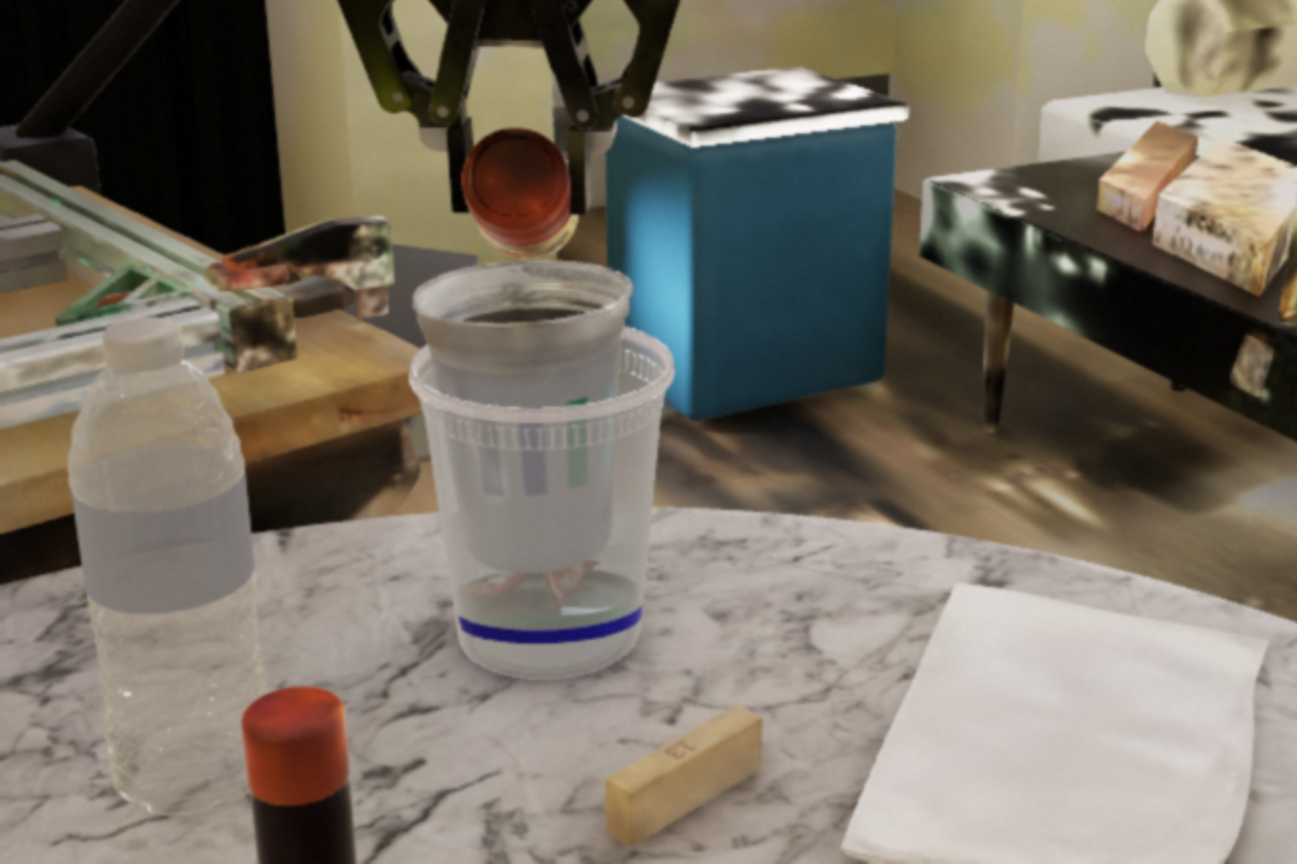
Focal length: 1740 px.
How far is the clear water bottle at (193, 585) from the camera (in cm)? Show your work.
Actual size: about 6.2 cm
Endpoints: (87, 597), (256, 579)
Size in pixels = sqrt((256 - 87)^2 + (597 - 579)^2) = 170 px
Distance = focal length * actual size / size in pixels = 1740 * 6.2 / 170 = 63.5 cm
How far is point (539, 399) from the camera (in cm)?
74.2
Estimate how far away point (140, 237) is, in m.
1.101
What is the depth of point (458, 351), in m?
0.737
